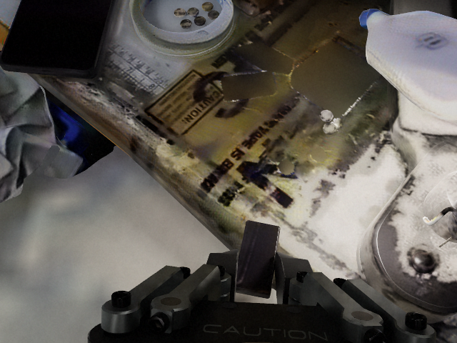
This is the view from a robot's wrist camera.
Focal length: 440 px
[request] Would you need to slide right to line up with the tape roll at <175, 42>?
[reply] No
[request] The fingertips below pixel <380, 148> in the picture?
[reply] Yes
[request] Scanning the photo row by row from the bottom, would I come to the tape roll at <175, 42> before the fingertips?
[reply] No
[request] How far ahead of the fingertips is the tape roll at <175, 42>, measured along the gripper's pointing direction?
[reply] 13.6 cm
